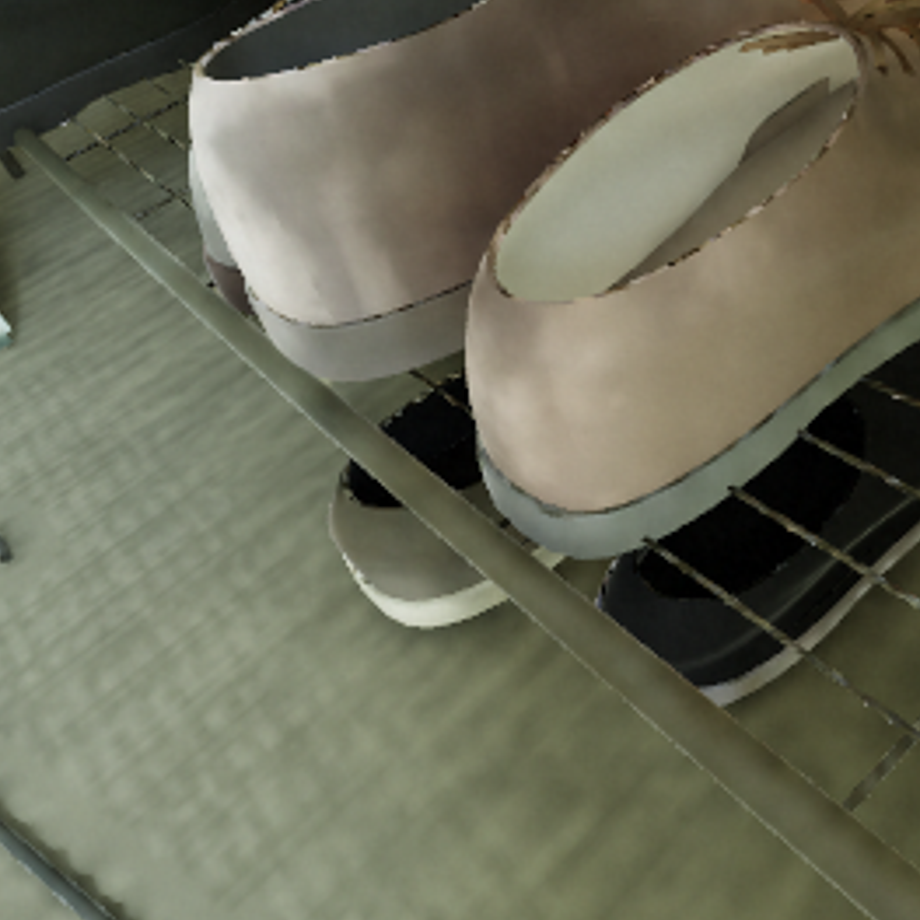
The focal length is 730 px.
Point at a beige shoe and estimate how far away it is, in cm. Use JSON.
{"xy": [648, 348], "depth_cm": 14.8}
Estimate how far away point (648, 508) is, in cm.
18.3
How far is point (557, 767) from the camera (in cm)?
27.9
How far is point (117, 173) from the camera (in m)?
0.666
